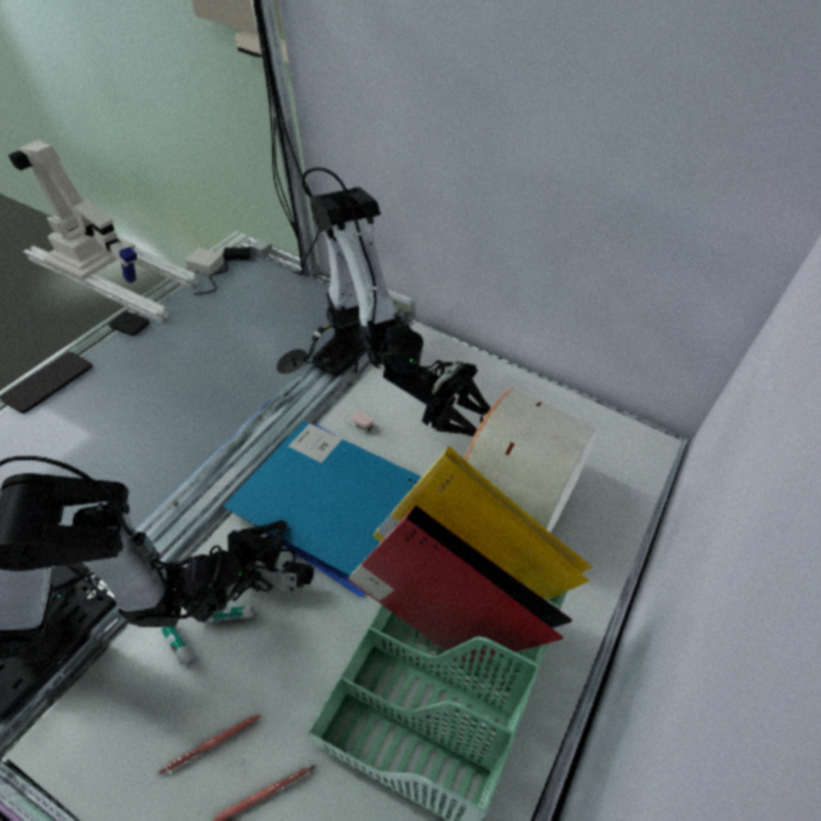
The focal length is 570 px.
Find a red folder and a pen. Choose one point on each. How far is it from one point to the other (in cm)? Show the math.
Red folder: at (455, 589), depth ≈ 73.1 cm
Pen: at (193, 753), depth ≈ 83.2 cm
Difference in the image plane ≈ 46.8 cm
Depth difference = 83.2 − 73.1 = 10.1 cm
Total distance = √(difference in the image plane² + depth difference²) = √(46.8² + 10.1²) = 47.9 cm
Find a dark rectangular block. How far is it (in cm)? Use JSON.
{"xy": [34, 396], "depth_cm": 120.5}
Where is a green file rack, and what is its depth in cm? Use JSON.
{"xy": [498, 747], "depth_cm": 72.4}
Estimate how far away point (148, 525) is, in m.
1.050
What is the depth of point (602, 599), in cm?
104.1
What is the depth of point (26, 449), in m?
1.135
